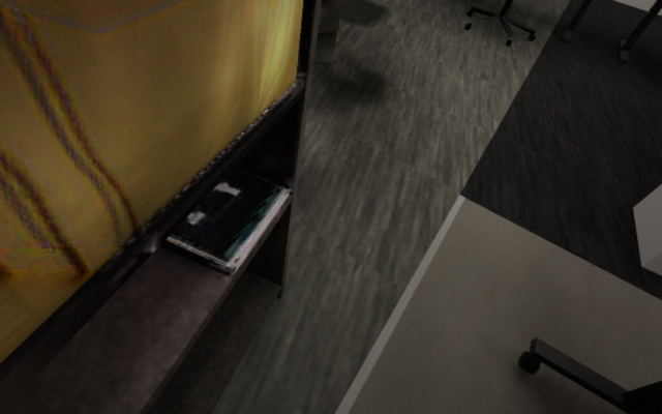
So how far is pixel <243, 252> from pixel <245, 233>? [inches] Reply in plain English. The distance from pixel <243, 252> to pixel <245, 233> is 1.8 in.
Does pixel <245, 233> or pixel <617, 405> sit farther from the camera? Reply in plain English. Out of pixel <245, 233> and pixel <617, 405>, the one further from the camera is pixel <617, 405>.
What's the depth to pixel <366, 287>? [inches] Reply in plain English. From the lens, pixel <366, 287> is about 45.9 in away.
